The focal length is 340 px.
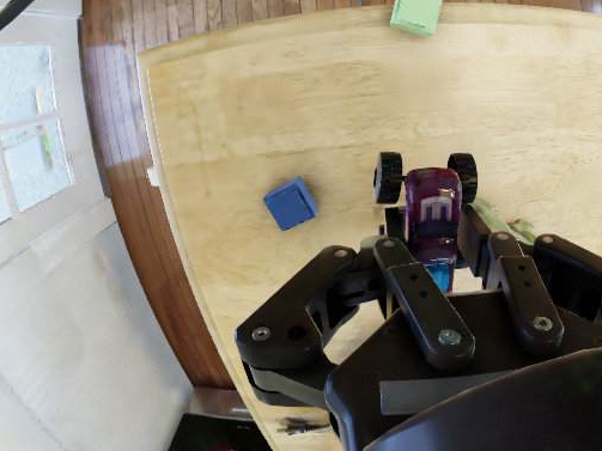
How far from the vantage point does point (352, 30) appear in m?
0.220

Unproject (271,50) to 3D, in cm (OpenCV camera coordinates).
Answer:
(-2.7, -13.3, 23.7)

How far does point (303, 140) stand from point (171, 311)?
64.31 inches

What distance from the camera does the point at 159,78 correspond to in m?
0.259

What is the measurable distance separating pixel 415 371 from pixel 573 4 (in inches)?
57.41

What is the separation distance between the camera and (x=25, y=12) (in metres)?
0.798

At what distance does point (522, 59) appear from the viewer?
20.3 cm

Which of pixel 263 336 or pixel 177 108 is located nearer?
pixel 263 336

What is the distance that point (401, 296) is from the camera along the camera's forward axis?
90 millimetres

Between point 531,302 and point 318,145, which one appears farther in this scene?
point 318,145

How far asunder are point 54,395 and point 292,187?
1347mm

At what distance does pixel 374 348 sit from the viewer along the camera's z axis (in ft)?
0.266

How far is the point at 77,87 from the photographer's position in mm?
1175

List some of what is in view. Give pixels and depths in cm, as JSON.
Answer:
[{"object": "green block", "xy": [414, 5], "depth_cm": 18.5}, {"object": "blue building block", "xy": [284, 203], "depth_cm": 26.3}]

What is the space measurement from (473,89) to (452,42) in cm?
4.1

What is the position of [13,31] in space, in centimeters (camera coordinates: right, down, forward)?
(-109.8, -62.3, 77.6)

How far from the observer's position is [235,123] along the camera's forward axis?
0.266 m

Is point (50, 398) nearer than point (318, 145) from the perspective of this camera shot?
No
